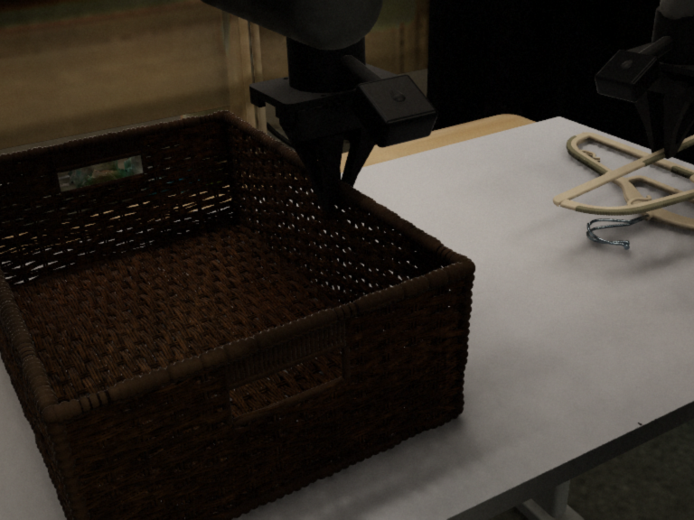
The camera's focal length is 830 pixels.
[request] Roughly how far is the brown wicker basket near <133, 440> from the point at <685, 236> in the actual scene? Answer in a sentence.
[reply] Taking depth into account, the brown wicker basket near <133, 440> and the point at <685, 236> are 0.59 m apart.
[request] Checking: how far is the point at <604, 23> from the point at <120, 172>? Answer in a sentence.
[reply] The distance separating the point at <604, 23> and the point at <120, 172> is roughly 1.44 m.
[request] Could you estimate how far the point at <176, 53> is from the camera? Answer in a sentence.
[reply] The point at <176, 53> lies at roughly 2.24 m from the camera.
[request] distance camera the brown wicker basket near <133, 440>
Answer in a sentence.
[reply] The distance between the camera and the brown wicker basket near <133, 440> comes out to 0.43 m.
